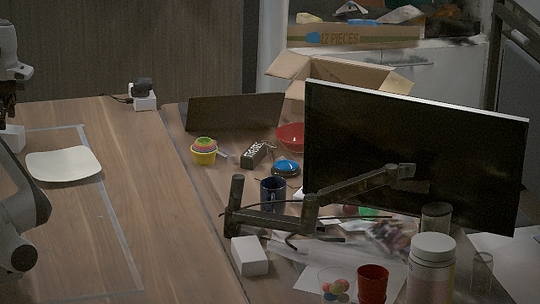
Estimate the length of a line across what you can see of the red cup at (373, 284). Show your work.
Actual span ≈ 7.5 cm
Edge pixels: (357, 284), (387, 284)
Apparent span = 387 − 357 = 30 px
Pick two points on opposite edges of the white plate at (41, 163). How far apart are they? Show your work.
Actual span ≈ 21.0 cm
Edge pixels: (28, 170), (96, 160)
Apparent span = √((96 − 28)² + (170 − 160)²) = 69 px
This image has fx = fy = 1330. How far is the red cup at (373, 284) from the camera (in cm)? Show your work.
Distance from the camera = focal length × actual span / apparent span = 1330 × 7.5 / 30 = 332.5 cm
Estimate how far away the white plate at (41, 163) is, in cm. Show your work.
Distance from the camera = focal length × actual span / apparent span = 1330 × 21.0 / 69 = 404.8 cm
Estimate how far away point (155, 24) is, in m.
5.685
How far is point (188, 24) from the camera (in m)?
5.695
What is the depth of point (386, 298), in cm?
355.0
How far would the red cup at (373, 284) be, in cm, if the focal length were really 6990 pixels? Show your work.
Distance from the camera = focal length × actual span / apparent span = 6990 × 7.5 / 30 = 1747.5 cm
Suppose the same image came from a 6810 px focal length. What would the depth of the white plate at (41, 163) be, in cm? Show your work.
Distance from the camera = focal length × actual span / apparent span = 6810 × 21.0 / 69 = 2072.6 cm
